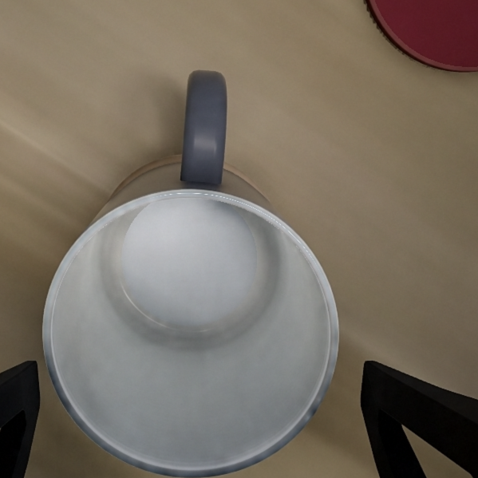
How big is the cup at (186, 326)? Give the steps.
True span ≈ 8.8 cm
Endpoints: (116, 188), (257, 463)
Span in pixels = sqrt((257 - 116)^2 + (463 - 188)^2) = 309 px
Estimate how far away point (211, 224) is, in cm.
24.1
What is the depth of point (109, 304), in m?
0.239
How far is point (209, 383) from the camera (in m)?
0.217
